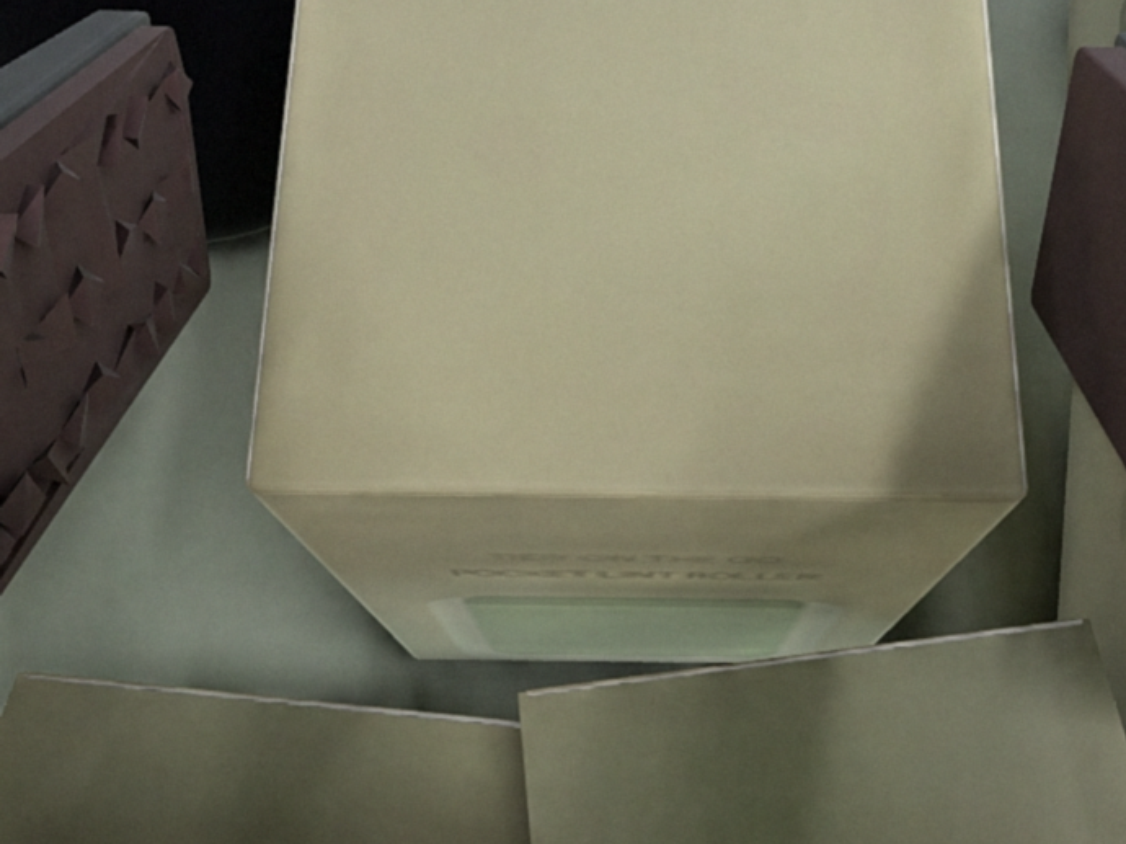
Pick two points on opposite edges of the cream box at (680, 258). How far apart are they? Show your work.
Physical size ≈ 4.8 cm
Edges: (269, 255), (1008, 261)
Size in pixels = sqrt((1008 - 269)^2 + (261 - 255)^2) = 739 px
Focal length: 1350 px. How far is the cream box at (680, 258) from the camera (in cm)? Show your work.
Distance = focal length * physical size / size in pixels = 1350 * 4.8 / 739 = 8.8 cm
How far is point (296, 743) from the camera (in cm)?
11.4
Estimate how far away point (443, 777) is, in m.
0.112
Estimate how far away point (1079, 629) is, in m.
0.114
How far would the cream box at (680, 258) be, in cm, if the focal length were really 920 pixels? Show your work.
Distance = focal length * physical size / size in pixels = 920 * 4.8 / 739 = 6.0 cm
